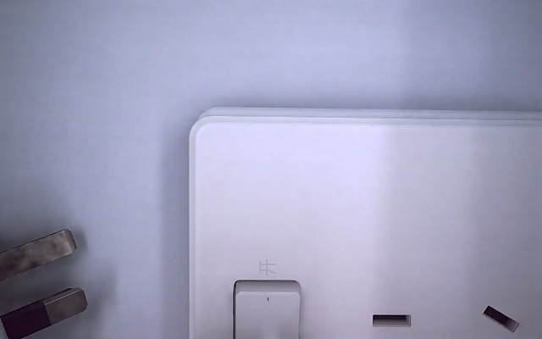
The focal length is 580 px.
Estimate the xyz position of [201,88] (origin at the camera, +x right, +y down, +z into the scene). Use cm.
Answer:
(-1.7, -2.0, 14.3)

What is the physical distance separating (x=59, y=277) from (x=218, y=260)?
0.050 metres

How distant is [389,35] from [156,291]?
87mm

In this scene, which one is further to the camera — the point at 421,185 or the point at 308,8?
the point at 308,8

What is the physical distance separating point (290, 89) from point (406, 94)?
0.094ft

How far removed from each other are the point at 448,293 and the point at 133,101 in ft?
0.281

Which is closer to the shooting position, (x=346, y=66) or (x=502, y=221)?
(x=502, y=221)

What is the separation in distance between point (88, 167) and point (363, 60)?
7.3cm

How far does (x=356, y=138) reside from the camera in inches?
4.69

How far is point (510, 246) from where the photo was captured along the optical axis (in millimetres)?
122

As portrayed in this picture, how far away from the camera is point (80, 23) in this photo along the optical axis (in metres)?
0.140

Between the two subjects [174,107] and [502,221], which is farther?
[174,107]

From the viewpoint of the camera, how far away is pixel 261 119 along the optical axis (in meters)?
0.119

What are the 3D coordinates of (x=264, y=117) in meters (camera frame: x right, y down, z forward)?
(-0.001, -0.011, 0.120)

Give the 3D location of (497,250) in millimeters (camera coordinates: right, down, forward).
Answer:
(48, 17, 123)

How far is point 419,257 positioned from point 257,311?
3.6 cm

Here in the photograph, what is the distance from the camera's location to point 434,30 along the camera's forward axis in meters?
0.142

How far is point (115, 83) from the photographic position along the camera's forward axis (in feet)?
0.466

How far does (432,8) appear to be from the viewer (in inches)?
5.58

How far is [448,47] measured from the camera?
0.468 ft

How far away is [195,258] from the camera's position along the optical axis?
122mm
